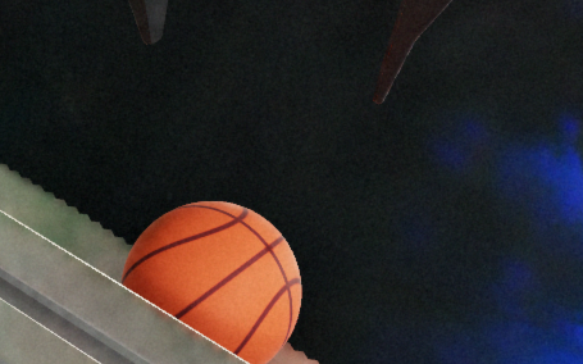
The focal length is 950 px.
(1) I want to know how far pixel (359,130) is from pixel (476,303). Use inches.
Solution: 3.7
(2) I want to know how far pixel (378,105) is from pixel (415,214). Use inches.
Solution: 2.3
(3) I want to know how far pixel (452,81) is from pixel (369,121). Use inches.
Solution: 1.8
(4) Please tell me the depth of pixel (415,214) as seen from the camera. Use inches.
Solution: 15.4
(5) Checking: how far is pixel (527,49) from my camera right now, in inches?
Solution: 17.7
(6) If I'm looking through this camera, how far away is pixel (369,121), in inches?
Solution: 16.5
